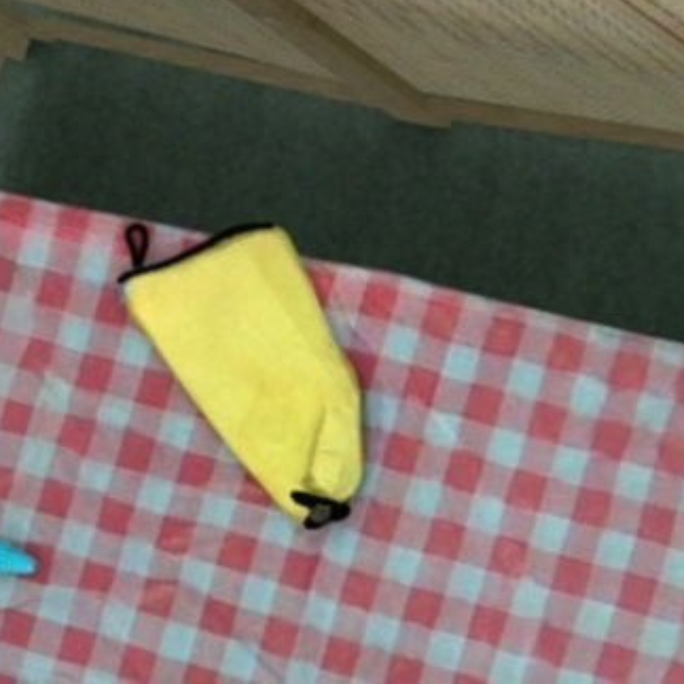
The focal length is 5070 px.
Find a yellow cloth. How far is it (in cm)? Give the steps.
Pixel: (244, 329)
Edge pixels: (194, 403), (321, 309)
Apparent size = √((321 - 194)² + (403 - 309)²) = 158 px
Actual size ≈ 14.2 cm
Depth = focal length · actual size / apparent size = 5070 · 14.2 / 158 = 455.7 cm
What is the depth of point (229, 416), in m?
4.493
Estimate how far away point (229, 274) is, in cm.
451.5
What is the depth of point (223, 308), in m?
4.513
